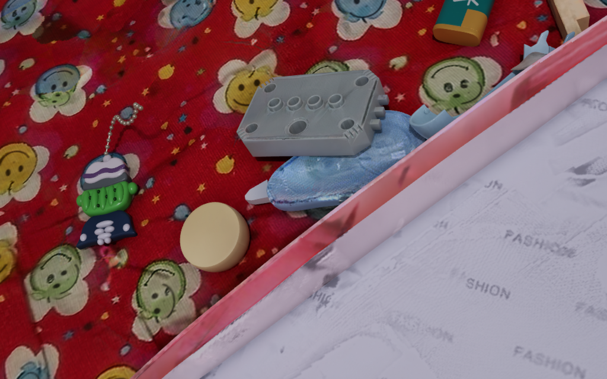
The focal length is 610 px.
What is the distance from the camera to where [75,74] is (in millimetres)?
355

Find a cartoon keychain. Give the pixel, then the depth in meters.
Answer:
(117, 189), 0.301 meters

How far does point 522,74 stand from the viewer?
233mm

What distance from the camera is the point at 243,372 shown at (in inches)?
9.81

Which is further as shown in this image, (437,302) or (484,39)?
(484,39)

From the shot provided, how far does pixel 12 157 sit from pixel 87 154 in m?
0.046

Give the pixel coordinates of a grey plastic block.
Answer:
(268, 124)

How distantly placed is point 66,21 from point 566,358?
0.331 meters

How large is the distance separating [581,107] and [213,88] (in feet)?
0.580

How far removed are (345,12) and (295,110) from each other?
2.99 inches

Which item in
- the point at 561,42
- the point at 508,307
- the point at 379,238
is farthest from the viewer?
the point at 561,42

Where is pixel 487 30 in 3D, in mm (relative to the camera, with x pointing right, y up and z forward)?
(86, 74, 287)

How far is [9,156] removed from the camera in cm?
34.0

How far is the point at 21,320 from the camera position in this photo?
0.288 meters

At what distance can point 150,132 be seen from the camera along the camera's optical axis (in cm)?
32.3

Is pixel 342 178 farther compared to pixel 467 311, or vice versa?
pixel 342 178

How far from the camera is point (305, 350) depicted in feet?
0.805

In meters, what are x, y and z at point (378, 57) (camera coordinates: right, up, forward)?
(0.037, 0.065, 0.301)

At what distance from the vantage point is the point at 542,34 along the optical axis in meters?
0.266
